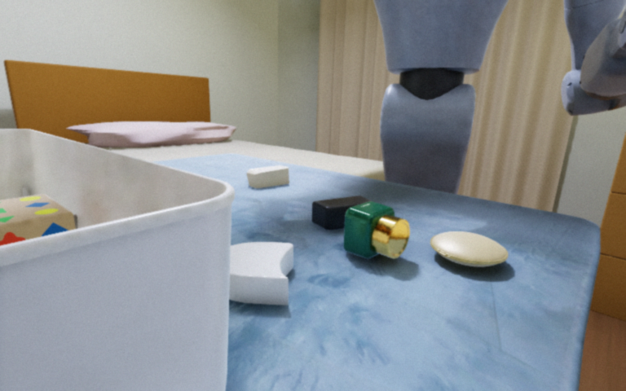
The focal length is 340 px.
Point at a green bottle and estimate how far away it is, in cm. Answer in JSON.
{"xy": [361, 228], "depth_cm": 26.2}
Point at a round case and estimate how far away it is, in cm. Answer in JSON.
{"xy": [460, 241], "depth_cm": 26.4}
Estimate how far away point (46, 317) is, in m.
0.075
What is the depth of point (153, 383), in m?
0.101
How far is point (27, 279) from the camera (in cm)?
7.0
